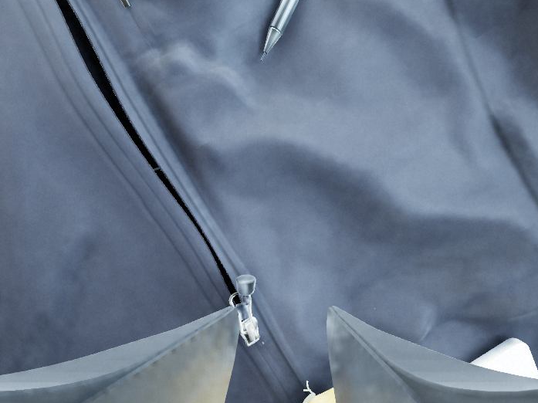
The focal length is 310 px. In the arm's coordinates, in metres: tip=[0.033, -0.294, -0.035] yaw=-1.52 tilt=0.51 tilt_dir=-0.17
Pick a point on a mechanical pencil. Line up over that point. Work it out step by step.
Mechanical pencil: pixel (272, 32)
Spot straight below the gripper: (275, 273)
Gap right in the image ~ 0.000 m
Gap up in the image ~ 0.118 m
Image right, in the arm's axes = (cos(yaw), sin(yaw)) = (cos(-1.52), sin(-1.52)) = (0.051, -0.999)
Image up, in the arm's axes = (-sin(yaw), cos(yaw)) = (0.999, 0.051)
Move = gap right * image right + gap up * image up = 0.000 * (0.051, -0.999) + 0.118 * (0.999, 0.051) = (0.118, 0.006) m
Target = tip + move = (0.033, -0.294) + (0.118, 0.006) = (0.151, -0.288) m
Length of the move = sqrt(0.118**2 + 0.006**2) = 0.118 m
Lined up already (within 0.02 m)? 0.118 >= 0.02, so no
